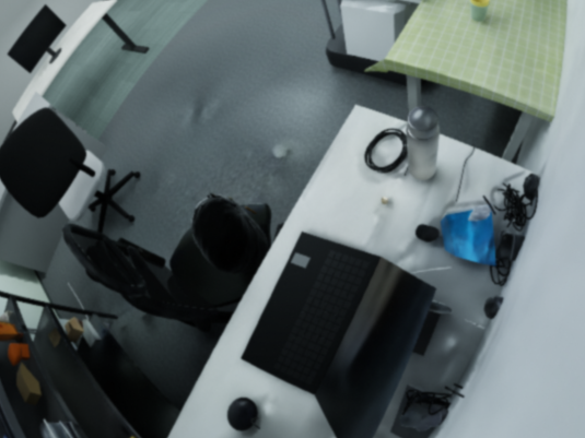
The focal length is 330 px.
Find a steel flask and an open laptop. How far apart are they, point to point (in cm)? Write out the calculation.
Steel flask: pixel (421, 169), depth ≈ 82.3 cm
Open laptop: pixel (348, 332), depth ≈ 76.2 cm
Difference in the image plane ≈ 45.0 cm
Depth difference = 82.3 - 76.2 = 6.1 cm
Distance = sqrt(difference in the image plane^2 + depth difference^2) = sqrt(45.0^2 + 6.1^2) = 45.4 cm
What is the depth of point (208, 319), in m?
0.953
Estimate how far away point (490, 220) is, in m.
0.751
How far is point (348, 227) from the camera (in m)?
0.887
